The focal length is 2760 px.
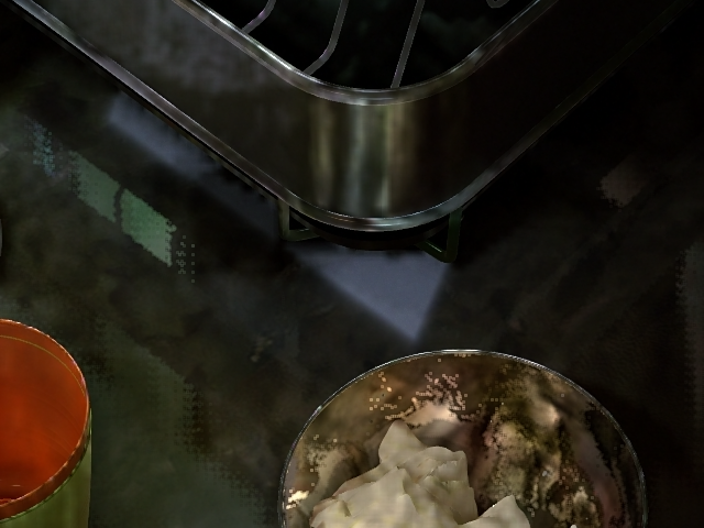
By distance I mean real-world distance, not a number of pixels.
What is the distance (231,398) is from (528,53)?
0.17 metres

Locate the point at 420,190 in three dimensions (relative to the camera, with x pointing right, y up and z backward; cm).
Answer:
(2.4, 2.6, -97.3)

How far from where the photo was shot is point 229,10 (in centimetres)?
109.8

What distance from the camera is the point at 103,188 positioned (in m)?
1.07

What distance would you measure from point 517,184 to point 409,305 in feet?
0.23

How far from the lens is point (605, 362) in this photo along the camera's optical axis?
1.01 meters

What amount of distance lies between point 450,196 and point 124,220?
142mm

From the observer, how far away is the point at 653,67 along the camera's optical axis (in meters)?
1.10

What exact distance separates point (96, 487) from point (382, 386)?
0.379 feet

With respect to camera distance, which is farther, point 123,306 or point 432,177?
point 123,306

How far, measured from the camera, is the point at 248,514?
977 mm

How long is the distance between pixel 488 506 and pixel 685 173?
0.17 m

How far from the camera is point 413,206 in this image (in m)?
0.98

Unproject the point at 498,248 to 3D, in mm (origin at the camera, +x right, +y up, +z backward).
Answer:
(56, 6, -1046)

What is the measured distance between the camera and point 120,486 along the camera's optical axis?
0.98 meters

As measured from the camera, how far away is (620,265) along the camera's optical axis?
1040 mm

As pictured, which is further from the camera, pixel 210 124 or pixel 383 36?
pixel 383 36

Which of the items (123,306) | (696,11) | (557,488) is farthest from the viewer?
(696,11)

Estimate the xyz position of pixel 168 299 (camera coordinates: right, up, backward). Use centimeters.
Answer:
(-6.9, -1.3, -103.5)

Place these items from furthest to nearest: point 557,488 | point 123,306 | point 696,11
1. point 696,11
2. point 123,306
3. point 557,488

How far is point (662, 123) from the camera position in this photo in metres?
1.08

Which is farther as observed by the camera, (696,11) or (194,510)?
(696,11)

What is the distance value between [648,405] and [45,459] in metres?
0.22
